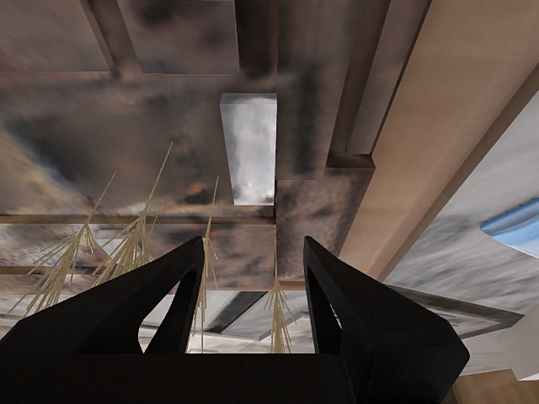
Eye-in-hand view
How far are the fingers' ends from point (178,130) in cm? About 8.4 cm straight-line.
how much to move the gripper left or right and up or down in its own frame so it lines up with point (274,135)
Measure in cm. Move 1.1 cm right and 4.5 cm up.
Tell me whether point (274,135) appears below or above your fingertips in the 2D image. Point (274,135) appears above the fingertips in the 2D image.
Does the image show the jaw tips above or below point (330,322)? The jaw tips appear above point (330,322) in the image.
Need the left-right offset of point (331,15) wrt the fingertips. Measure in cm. 3.5 cm right or so.
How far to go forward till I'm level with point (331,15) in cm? 3.3 cm or so.
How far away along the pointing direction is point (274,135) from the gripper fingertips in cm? Roughly 4.1 cm ahead of the tips.
